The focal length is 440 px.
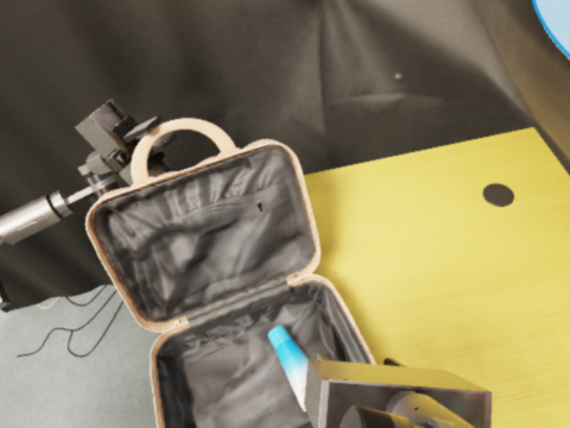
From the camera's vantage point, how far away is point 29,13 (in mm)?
846

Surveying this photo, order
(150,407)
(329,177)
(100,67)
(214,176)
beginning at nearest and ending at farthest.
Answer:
(214,176) < (329,177) < (100,67) < (150,407)

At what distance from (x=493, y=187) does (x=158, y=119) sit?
2.064 feet

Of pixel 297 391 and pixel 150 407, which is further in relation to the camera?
pixel 150 407

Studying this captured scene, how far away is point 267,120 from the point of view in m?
1.136

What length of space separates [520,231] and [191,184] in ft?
1.909

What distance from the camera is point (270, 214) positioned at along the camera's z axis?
667 millimetres

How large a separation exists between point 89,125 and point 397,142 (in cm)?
79.5

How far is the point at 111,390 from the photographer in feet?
4.764

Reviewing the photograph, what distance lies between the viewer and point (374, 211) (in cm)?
84.3

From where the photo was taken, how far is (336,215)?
84.8 centimetres

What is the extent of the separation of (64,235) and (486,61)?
50.44 inches

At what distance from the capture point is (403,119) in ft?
3.690

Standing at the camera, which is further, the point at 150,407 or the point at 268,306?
the point at 150,407

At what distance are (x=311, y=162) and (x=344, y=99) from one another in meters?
0.195

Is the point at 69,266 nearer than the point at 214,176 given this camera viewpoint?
No

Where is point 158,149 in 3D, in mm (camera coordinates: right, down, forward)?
(-174, -89, 603)

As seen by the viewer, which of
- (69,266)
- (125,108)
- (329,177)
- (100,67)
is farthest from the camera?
(69,266)

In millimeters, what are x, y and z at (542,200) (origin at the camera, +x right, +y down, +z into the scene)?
(482, -26, 811)

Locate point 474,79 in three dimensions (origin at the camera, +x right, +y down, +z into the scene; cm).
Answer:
(44.5, -31.6, 101.8)

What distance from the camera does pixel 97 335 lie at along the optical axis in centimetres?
157.1

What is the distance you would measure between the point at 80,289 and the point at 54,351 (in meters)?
0.227

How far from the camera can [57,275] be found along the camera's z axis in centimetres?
153.6
